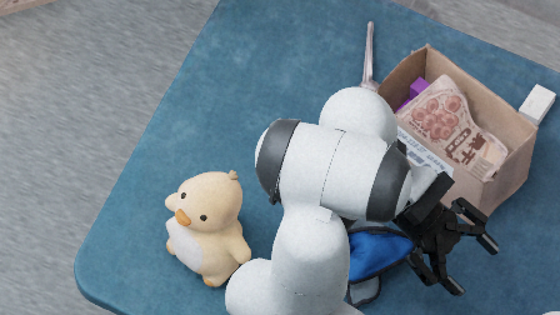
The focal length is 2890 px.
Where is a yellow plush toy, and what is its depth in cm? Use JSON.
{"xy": [219, 254], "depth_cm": 454.9}
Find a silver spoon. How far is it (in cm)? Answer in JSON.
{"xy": [366, 84], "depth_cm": 477.6}
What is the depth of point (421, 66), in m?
4.712
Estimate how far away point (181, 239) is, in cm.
454.3
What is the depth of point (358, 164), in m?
3.922
